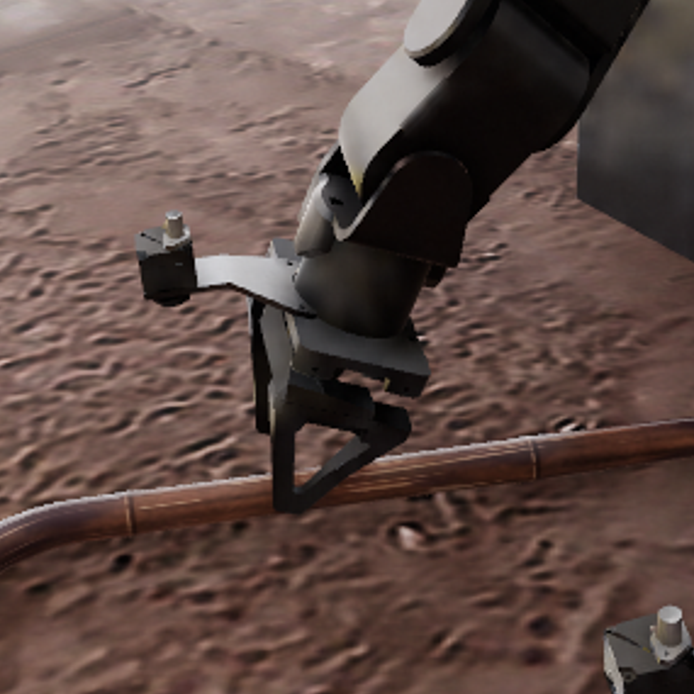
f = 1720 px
Prompt: depth check: the surface at [607, 79] beyond the surface at [329, 364]? Reply YES or NO.
Response: YES

Prompt: Which object lies further away from the lens, the surface at [644, 52] or the surface at [439, 269]?
Response: The surface at [644, 52].

Prompt: What distance separates the surface at [607, 79] from the surface at [644, 52]?
Response: My estimate is 3.9 cm.

Prompt: What's the as-the-crow-flies distance from the surface at [439, 269] to the surface at [356, 315]?
Response: roughly 4.5 cm

Prompt: Distance between the surface at [317, 281] and the surface at [551, 57] please
Response: It comes to 14.7 cm.

Prompt: How far from the camera would you say the surface at [317, 281] is?
Response: Estimated at 78.7 cm.

Prompt: In this picture, how far from the camera is the surface at [356, 315]?
Response: 78.5 cm from the camera.

